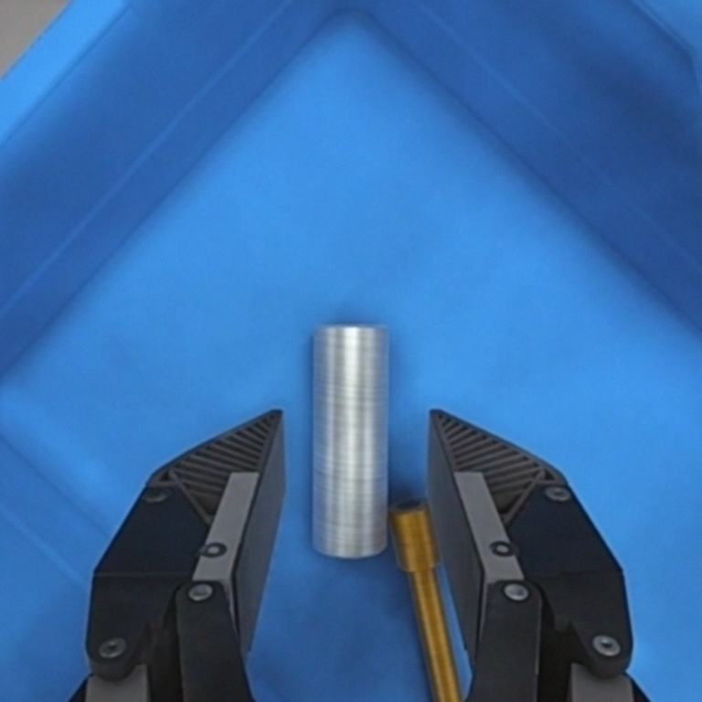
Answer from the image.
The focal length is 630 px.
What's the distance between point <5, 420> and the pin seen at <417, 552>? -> 0.147 meters
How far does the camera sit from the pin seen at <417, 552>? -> 0.201 meters
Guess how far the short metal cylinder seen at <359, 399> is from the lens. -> 0.191 meters
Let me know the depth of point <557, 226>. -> 0.213 meters
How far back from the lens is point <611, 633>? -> 0.094 meters
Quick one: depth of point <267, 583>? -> 0.218 meters
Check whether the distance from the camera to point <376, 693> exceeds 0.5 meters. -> no
